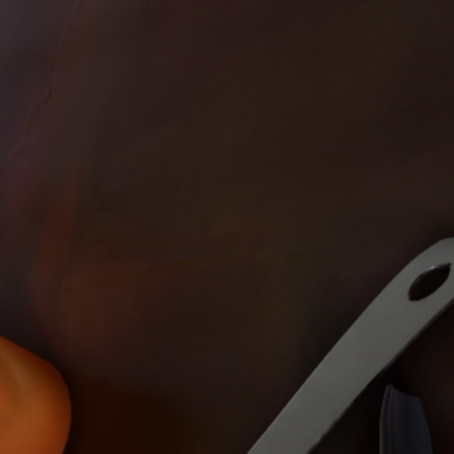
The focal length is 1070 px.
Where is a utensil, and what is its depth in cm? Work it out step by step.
Location: (391, 321)
Edges: (347, 330), (386, 370)
Size in the image = sqrt((386 - 347)**2 + (370 - 330)**2) = 56 px
True size ~ 2.0 cm
Depth = focal length * true size / size in the image = 1070 * 2.0 / 56 = 38.2 cm
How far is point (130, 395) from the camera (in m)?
0.44
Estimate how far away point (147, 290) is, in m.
0.46
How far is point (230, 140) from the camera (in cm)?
46.5
